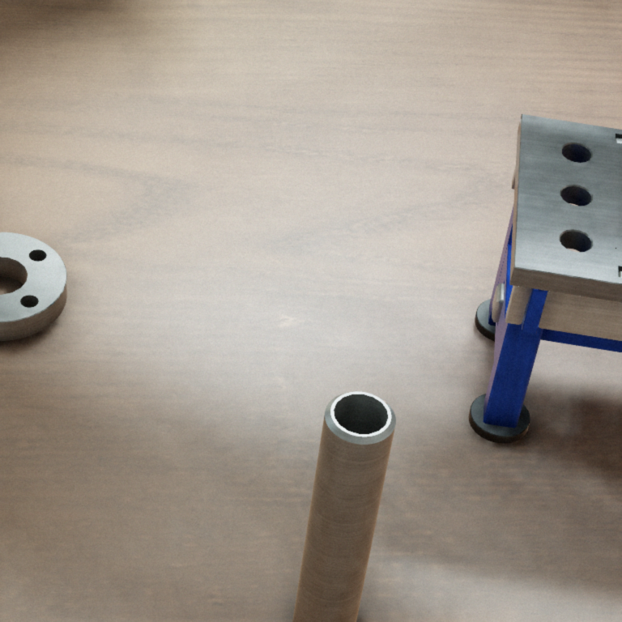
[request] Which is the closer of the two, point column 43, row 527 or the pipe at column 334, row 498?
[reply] The pipe at column 334, row 498
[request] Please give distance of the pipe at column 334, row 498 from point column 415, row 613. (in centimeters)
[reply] About 8.4 cm
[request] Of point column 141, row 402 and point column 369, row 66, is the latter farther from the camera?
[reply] Yes
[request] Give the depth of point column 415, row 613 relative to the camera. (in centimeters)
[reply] About 53.0 cm
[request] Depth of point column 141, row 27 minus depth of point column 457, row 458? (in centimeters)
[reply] About 17.4 cm
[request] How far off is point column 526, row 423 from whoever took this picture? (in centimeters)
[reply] About 59.0 cm
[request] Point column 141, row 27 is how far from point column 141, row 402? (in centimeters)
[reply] About 23.7 cm
